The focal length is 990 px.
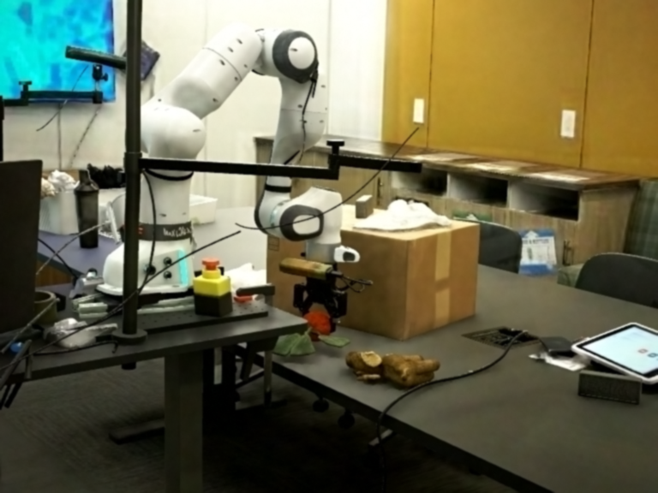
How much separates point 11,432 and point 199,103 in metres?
2.096

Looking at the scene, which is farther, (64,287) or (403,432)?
(64,287)

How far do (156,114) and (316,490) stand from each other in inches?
66.04

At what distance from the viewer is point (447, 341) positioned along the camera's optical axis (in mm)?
2500

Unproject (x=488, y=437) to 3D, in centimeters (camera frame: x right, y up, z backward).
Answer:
(30.3, -36.3, -187.2)

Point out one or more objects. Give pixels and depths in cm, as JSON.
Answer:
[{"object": "white cloth", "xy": [414, 217], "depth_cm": 259.0}, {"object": "shaker bottle", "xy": [91, 204], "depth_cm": 352.2}, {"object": "emergency stop button", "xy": [210, 290], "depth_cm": 206.3}]

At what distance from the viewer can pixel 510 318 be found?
8.947 ft

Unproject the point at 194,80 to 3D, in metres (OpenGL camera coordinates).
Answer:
(-0.287, 0.353, -2.098)

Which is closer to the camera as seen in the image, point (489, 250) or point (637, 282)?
point (637, 282)

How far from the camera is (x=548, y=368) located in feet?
7.540

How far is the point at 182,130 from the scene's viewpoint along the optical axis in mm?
2007

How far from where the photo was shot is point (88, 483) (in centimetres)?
331.0

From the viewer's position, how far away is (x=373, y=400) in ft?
6.762

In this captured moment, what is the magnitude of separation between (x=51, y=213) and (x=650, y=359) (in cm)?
242.3

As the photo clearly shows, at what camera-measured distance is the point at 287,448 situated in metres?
3.637

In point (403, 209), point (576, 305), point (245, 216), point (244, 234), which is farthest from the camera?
point (245, 216)

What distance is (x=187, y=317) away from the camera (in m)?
2.059

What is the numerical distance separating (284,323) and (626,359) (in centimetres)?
78.5
